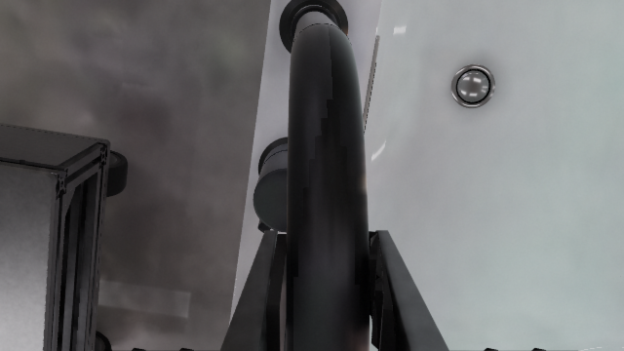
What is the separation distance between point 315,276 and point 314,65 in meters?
0.067

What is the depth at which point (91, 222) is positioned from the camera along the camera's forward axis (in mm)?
730

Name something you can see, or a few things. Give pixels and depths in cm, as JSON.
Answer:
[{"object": "black faucet spout", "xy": [315, 257], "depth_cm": 15.8}]

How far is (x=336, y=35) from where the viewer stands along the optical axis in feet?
0.681

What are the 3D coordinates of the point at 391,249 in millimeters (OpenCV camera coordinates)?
(22, 20, 166)

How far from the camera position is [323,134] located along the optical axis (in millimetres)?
169

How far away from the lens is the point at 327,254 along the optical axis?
0.157 meters

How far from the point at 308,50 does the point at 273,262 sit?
7.5cm

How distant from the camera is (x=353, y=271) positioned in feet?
0.521

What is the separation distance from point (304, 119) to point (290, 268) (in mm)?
43

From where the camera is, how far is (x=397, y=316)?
5.28 inches

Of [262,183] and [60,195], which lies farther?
[60,195]

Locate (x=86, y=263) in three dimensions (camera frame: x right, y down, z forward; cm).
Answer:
(-27.6, 10.8, 74.3)

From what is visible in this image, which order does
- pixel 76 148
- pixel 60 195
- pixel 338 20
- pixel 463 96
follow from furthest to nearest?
pixel 463 96
pixel 76 148
pixel 60 195
pixel 338 20

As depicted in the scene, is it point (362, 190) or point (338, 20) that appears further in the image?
point (338, 20)

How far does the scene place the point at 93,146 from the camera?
700 millimetres

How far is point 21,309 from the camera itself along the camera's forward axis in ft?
2.007

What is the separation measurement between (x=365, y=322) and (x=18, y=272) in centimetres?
53.9
